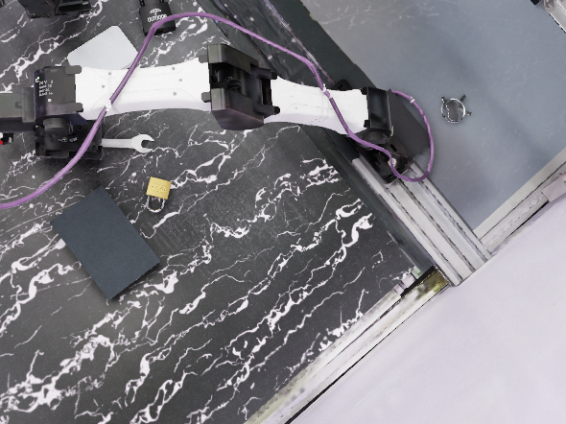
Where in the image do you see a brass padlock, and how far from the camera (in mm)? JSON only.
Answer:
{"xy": [154, 188], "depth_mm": 1273}

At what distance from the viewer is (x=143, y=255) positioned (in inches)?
48.96

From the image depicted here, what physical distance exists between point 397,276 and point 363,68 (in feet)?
1.266

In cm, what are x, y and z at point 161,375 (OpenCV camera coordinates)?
(-20.0, 26.9, 124.3)

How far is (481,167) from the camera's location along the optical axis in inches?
54.81

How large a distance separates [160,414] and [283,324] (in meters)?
0.250

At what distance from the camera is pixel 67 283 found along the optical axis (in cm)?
124.0

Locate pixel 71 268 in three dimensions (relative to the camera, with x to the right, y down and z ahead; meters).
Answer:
(-0.349, 0.093, 1.245)

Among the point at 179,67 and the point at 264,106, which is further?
the point at 264,106

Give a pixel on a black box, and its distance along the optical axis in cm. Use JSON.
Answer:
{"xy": [80, 229], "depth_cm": 123.3}

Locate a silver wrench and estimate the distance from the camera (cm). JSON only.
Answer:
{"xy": [133, 141], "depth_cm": 128.6}

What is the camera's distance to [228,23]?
1143 mm

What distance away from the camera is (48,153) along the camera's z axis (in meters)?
1.182

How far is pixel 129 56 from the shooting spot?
1289mm

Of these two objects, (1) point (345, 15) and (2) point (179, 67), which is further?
(1) point (345, 15)

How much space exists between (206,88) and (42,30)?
1.529 ft

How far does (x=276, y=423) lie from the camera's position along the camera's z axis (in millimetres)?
1298

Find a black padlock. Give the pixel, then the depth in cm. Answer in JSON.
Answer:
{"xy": [156, 12], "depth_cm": 130.4}

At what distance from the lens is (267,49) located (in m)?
1.361

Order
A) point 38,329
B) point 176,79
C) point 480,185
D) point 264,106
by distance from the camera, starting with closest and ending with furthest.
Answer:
point 176,79 → point 264,106 → point 38,329 → point 480,185

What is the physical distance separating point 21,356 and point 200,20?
64.9cm
